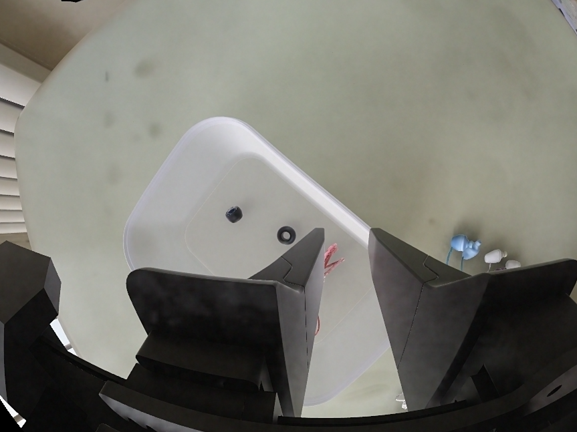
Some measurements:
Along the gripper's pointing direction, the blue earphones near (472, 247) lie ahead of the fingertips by 6 cm.
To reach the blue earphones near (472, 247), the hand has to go right.
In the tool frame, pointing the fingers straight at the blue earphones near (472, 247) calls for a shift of 11 cm right and 5 cm down.
